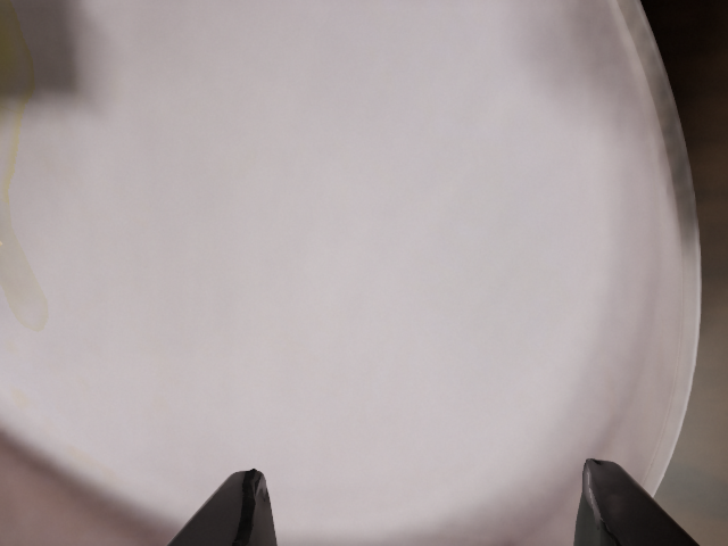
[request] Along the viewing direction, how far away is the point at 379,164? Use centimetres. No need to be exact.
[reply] Its depth is about 14 cm.
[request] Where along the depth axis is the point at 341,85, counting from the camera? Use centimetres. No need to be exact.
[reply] I'd estimate 14 cm.
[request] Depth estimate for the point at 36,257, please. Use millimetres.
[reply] 184 mm, roughly.
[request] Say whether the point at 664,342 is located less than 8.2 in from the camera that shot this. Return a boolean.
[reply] true
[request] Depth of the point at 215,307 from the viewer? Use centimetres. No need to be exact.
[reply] About 17 cm from the camera.
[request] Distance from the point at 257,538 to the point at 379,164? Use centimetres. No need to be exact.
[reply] approx 7 cm
